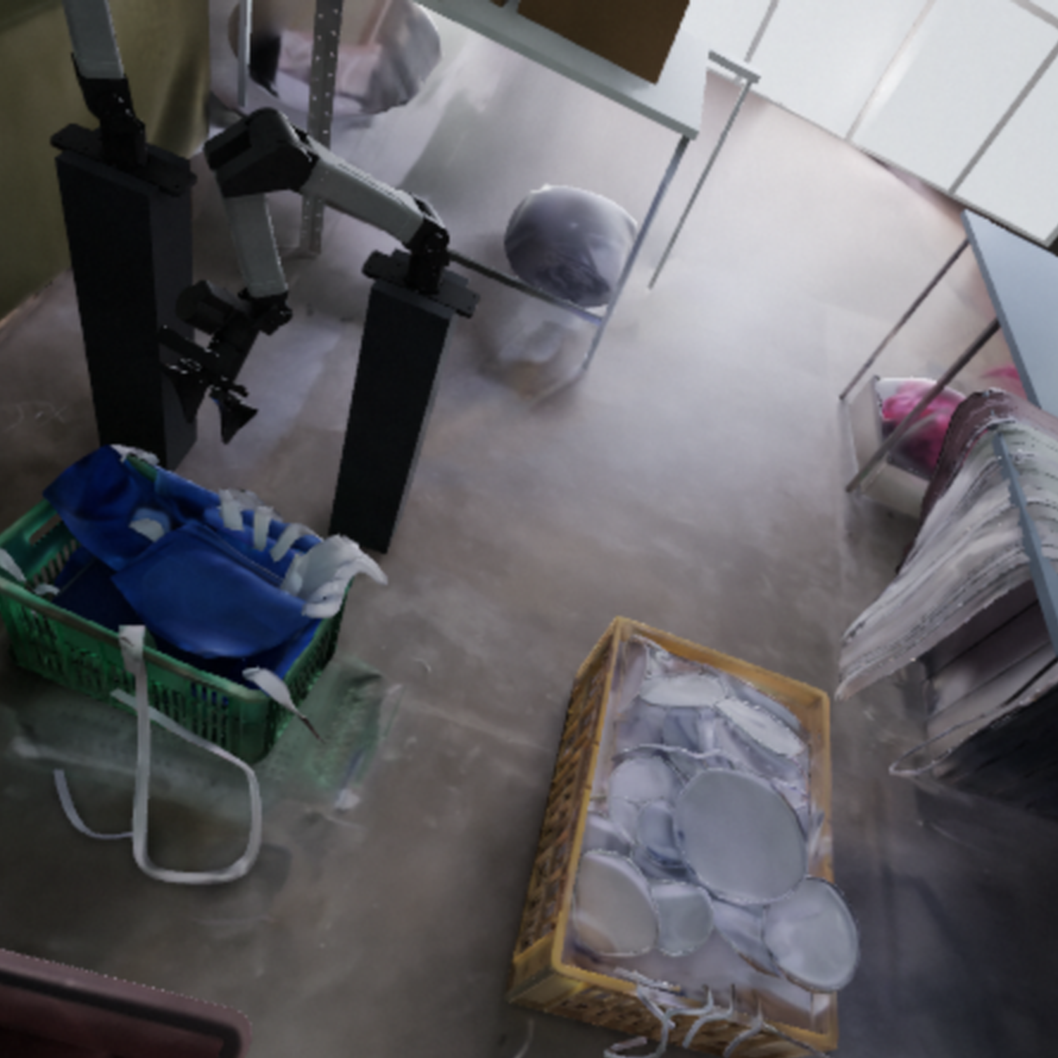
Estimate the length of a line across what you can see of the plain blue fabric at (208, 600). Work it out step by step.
Real span ≈ 20.5 cm
Edges: (168, 641), (249, 561)
Apparent span = √((249 − 168)² + (641 − 561)²) = 114 px
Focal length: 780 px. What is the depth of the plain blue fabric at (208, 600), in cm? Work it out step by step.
Depth = focal length × real span ÷ apparent span = 780 × 20.5 ÷ 114 = 140.3 cm
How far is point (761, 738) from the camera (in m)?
1.550
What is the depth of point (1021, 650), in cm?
196.0
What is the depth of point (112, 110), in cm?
117.9
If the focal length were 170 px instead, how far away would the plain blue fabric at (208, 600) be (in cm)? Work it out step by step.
Depth = focal length × real span ÷ apparent span = 170 × 20.5 ÷ 114 = 30.6 cm
